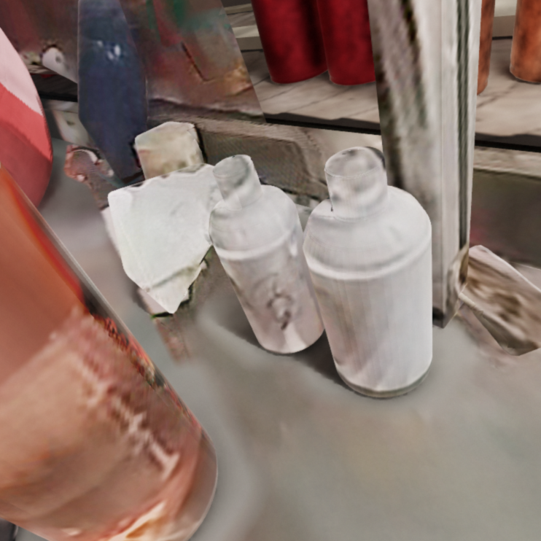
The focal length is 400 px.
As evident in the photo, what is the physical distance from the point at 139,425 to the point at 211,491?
0.222 ft

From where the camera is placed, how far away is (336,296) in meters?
0.168

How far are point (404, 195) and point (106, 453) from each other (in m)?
0.147

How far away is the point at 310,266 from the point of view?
0.171m

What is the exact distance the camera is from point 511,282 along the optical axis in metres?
0.227

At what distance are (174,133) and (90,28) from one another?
162 mm

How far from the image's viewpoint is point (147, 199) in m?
0.331

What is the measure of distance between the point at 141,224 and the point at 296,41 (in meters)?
0.286

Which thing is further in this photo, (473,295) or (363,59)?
(363,59)

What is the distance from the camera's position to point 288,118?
405 mm

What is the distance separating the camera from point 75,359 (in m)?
0.119

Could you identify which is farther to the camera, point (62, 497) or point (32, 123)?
point (32, 123)

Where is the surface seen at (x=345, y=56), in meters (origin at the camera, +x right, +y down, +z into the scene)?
(0.075, -0.212, 0.407)

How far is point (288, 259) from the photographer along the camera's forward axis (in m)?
0.207

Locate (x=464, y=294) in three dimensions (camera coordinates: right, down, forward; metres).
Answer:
(0.114, 0.014, 0.230)

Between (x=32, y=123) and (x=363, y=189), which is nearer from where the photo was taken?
(x=363, y=189)

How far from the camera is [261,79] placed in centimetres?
53.2
